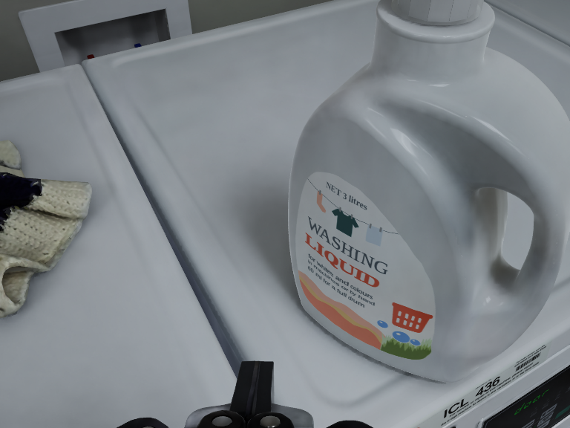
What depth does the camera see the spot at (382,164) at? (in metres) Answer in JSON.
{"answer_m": 0.284}

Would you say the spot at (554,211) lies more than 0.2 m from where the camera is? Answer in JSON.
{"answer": true}

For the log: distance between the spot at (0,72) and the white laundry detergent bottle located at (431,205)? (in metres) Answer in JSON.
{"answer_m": 0.802}

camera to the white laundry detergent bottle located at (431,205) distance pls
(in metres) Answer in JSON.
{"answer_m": 0.283}

